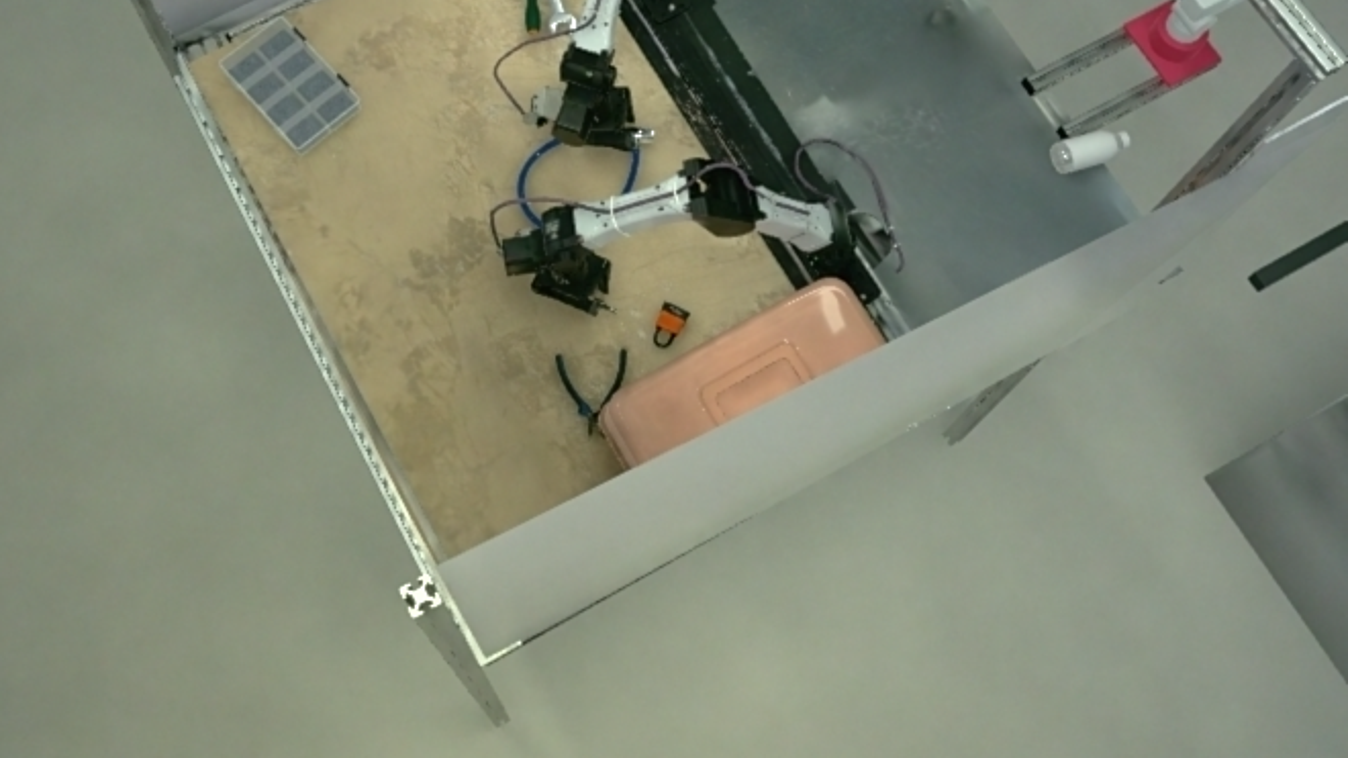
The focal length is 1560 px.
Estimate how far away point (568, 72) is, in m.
2.398
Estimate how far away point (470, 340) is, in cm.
251.5
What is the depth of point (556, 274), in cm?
240.4
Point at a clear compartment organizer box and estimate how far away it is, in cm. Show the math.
Location: (317, 109)
Edge pixels: (261, 112), (320, 57)
Size in pixels = √((320 - 261)² + (112 - 57)²) = 81 px
Real size ≈ 13.9 cm
Depth = focal length × real size / size in pixels = 1560 × 13.9 / 81 = 267.7 cm
